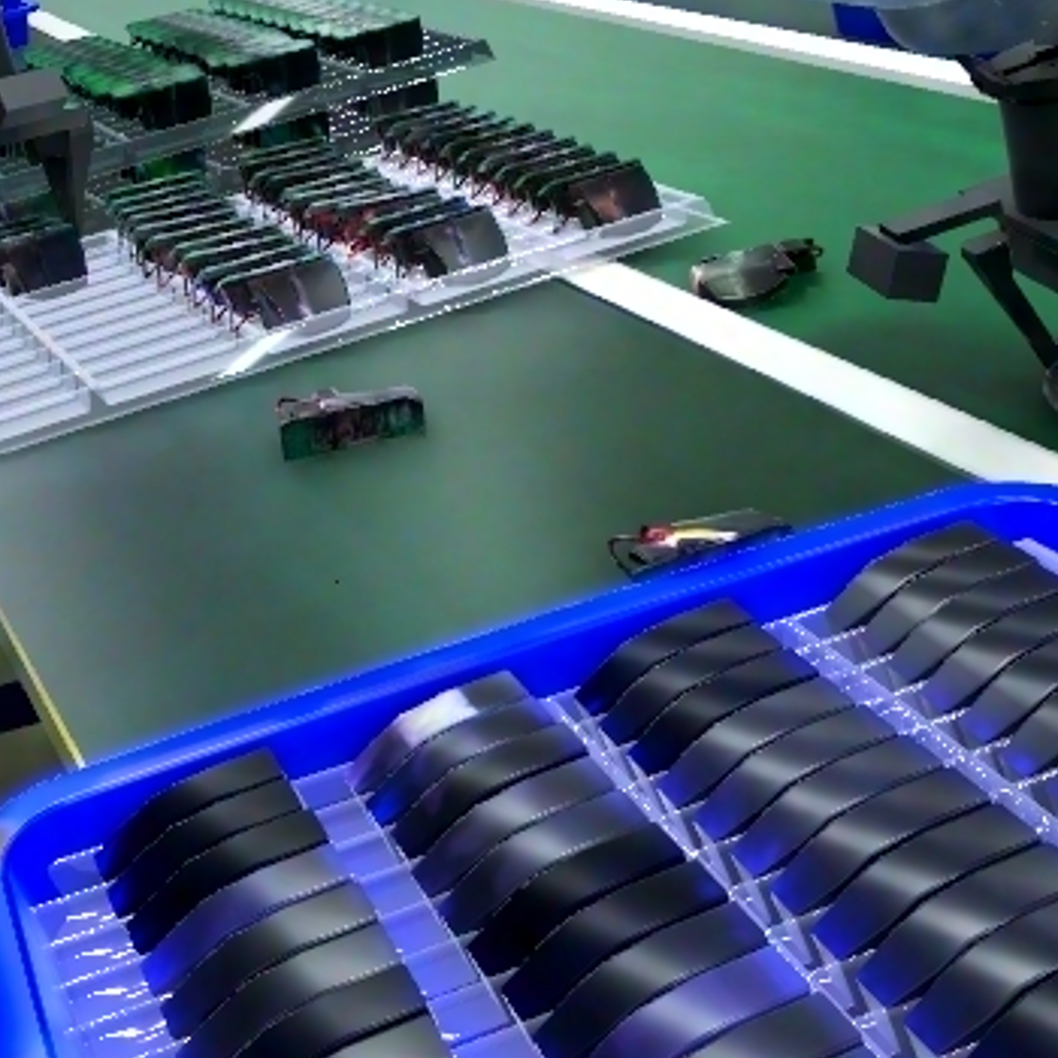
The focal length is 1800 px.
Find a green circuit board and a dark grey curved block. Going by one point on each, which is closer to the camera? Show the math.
Green circuit board: pixel (300, 279), depth: about 107.8 cm
Dark grey curved block: pixel (424, 720), depth: about 60.7 cm
Depths: 60.7 < 107.8
Closer: dark grey curved block
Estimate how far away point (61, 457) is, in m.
0.980
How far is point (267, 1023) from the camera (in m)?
0.484
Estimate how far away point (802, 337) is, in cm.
98.5
